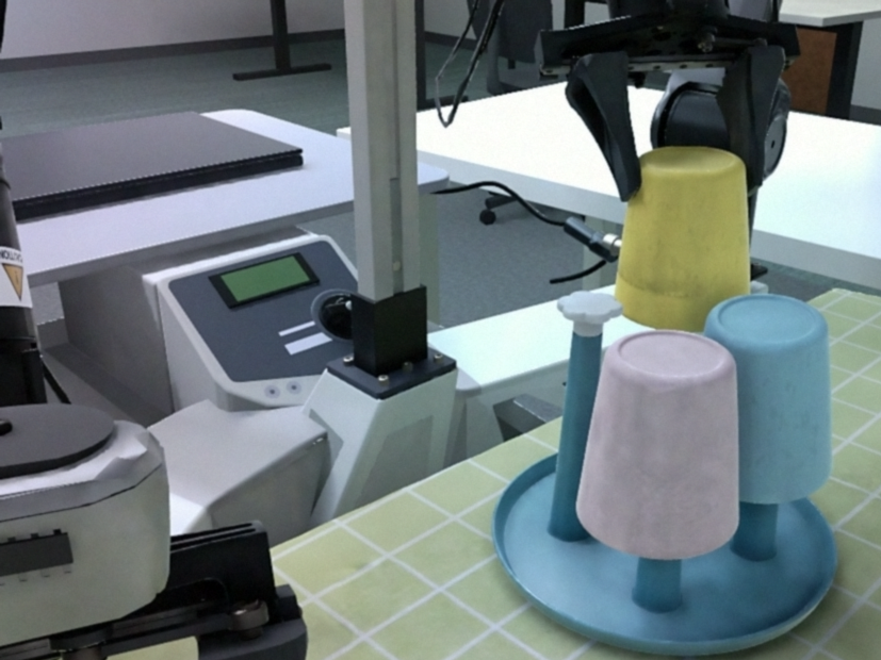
Q: Check whether the width of the pink cup at pixel [666, 480] is under 40mm. True or false?
A: false
Q: camera to the pink cup at pixel [666, 480] distance pls
Use millimeters.
A: 414mm
Q: Longest side of the pink cup at pixel [666, 480] — how long (millimeters)?
A: 102mm
